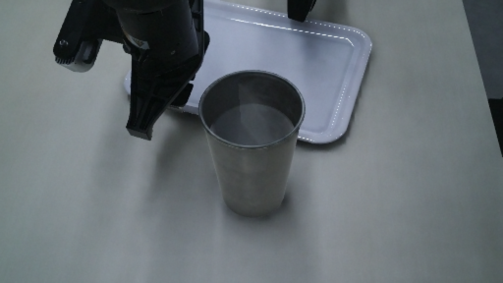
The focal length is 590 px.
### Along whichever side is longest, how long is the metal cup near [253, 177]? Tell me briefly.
I'd put the metal cup near [253, 177] at 13.3 centimeters.

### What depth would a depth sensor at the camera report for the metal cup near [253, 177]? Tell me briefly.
Estimated at 50.3 centimeters.

